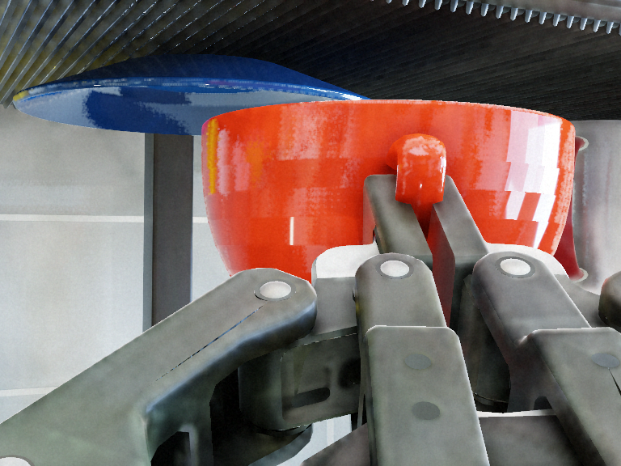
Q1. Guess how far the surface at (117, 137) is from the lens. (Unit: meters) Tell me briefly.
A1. From the viewpoint of this photo, the surface at (117, 137) is 0.535 m away.

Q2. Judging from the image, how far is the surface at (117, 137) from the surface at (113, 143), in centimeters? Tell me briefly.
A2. The distance from the surface at (117, 137) to the surface at (113, 143) is 0.4 cm.

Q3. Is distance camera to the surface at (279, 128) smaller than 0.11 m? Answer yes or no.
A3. no

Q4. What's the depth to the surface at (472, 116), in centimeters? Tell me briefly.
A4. The depth of the surface at (472, 116) is 17.8 cm.

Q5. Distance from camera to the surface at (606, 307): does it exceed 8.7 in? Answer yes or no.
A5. no

